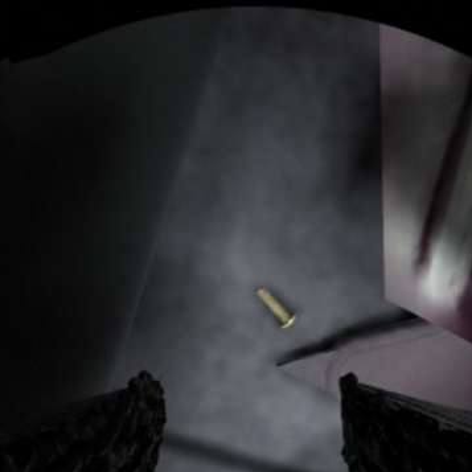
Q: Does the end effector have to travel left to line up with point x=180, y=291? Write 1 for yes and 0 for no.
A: 1
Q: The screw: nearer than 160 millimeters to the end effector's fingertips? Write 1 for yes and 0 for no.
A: 1
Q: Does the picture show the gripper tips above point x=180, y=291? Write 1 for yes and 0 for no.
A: 0
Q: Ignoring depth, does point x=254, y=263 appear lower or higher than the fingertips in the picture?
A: higher
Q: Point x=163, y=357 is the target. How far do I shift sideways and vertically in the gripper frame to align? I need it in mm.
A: 55 millimeters to the left, then 41 millimeters down
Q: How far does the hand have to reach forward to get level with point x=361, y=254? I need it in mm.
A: 125 millimeters
